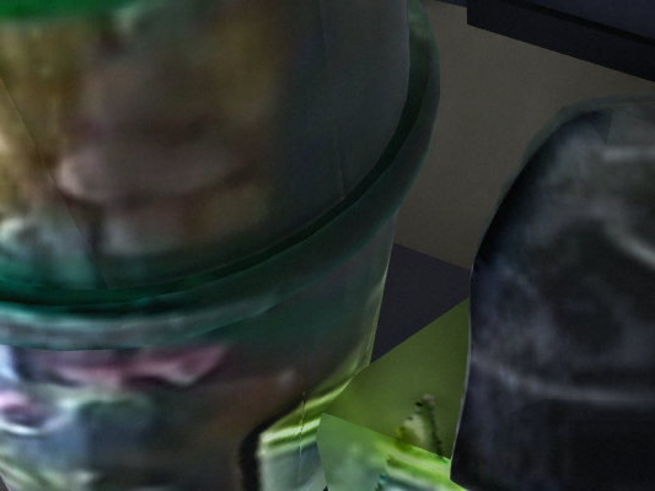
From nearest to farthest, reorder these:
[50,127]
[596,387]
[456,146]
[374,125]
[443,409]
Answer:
[50,127], [374,125], [596,387], [443,409], [456,146]

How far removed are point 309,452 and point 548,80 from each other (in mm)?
123

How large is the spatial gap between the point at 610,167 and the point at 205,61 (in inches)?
4.65

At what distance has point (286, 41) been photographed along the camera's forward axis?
33.8 centimetres

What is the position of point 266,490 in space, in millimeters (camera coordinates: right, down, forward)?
(-15, 59, 485)

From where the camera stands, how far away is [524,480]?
0.433 meters

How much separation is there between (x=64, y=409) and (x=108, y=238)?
0.073 meters

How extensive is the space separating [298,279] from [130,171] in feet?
0.174

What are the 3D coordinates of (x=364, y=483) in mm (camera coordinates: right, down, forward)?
(9, 57, 483)

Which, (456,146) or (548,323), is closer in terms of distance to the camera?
(548,323)

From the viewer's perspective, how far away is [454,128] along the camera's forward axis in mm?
569

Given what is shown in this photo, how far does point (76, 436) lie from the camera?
43.7 centimetres

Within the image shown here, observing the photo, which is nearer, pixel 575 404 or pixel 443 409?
pixel 575 404

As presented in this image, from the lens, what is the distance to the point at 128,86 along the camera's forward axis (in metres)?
0.325

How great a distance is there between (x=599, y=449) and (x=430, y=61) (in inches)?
3.52

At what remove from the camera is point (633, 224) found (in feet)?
1.364

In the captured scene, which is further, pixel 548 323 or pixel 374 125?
pixel 548 323

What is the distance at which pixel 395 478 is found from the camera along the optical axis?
475 millimetres

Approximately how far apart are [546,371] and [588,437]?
0.056ft

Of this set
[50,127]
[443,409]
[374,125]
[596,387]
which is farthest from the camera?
[443,409]

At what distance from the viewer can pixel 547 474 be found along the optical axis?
0.430 metres

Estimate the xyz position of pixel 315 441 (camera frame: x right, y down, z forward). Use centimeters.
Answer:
(-0.3, 4.7, 48.2)

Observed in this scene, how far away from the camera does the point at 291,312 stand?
408mm
